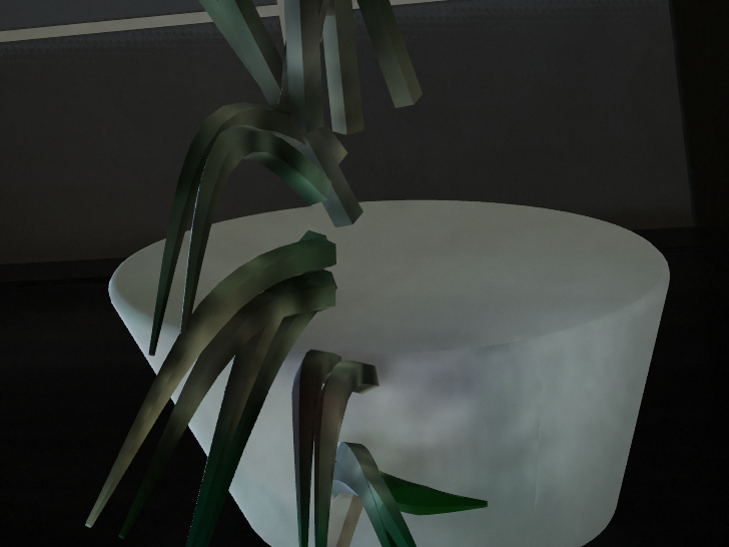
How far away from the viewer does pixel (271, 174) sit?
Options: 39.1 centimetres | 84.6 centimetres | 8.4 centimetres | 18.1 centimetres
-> 84.6 centimetres
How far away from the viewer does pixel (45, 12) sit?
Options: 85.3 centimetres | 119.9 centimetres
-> 85.3 centimetres
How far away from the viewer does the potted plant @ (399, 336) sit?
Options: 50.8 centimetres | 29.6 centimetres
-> 50.8 centimetres
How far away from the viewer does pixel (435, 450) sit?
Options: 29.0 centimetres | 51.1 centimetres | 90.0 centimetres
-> 51.1 centimetres
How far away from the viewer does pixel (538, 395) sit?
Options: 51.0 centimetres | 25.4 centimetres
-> 51.0 centimetres
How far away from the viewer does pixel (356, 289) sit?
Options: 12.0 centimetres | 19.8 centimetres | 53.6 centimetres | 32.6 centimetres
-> 53.6 centimetres
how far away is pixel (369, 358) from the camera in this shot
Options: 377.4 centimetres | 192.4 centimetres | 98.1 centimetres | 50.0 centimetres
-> 50.0 centimetres
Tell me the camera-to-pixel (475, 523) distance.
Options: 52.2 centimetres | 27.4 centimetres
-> 52.2 centimetres
